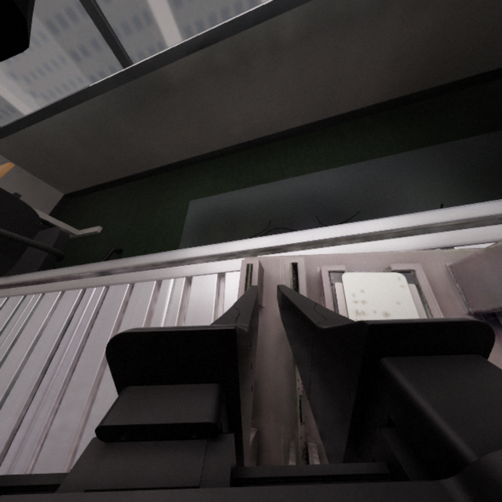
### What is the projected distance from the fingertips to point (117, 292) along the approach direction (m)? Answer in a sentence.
To be level with point (117, 292), the gripper must still advance 0.084m.

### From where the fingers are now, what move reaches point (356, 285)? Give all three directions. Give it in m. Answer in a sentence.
In the end effector's own frame, reaching point (356, 285) takes a move of 0.064m right, 0.002m up and 0.006m forward.

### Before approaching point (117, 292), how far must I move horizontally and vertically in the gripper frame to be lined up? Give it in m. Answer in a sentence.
The in-plane displacement from the gripper axis to point (117, 292) amounts to 0.176m left and 0.045m down.

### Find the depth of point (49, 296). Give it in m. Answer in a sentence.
Seen from the camera, point (49, 296) lies at a depth of 0.228m.

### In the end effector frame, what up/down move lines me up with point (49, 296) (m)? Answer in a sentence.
To bring the jaws onto point (49, 296) vertically in the wrist view, the gripper should travel 0.066m down.

